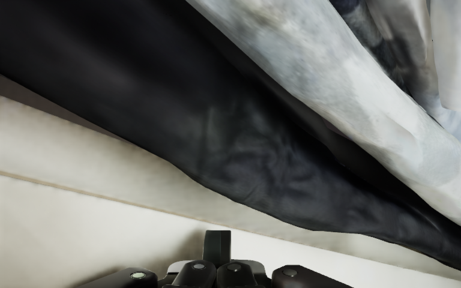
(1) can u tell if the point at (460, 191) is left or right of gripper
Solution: Right
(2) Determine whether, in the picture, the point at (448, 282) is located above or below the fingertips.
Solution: Below
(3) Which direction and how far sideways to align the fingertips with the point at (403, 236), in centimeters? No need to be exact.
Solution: 11 centimeters to the right
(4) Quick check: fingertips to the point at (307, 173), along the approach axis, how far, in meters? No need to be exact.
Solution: 0.04 meters
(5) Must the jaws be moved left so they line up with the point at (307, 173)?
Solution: No
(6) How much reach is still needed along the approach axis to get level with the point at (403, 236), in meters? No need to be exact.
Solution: 0.09 meters
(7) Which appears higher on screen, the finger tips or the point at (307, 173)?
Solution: The point at (307, 173)
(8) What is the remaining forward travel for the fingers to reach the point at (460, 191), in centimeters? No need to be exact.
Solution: 2 centimeters
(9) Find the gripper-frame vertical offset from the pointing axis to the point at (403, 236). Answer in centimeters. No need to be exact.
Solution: 3 centimeters down
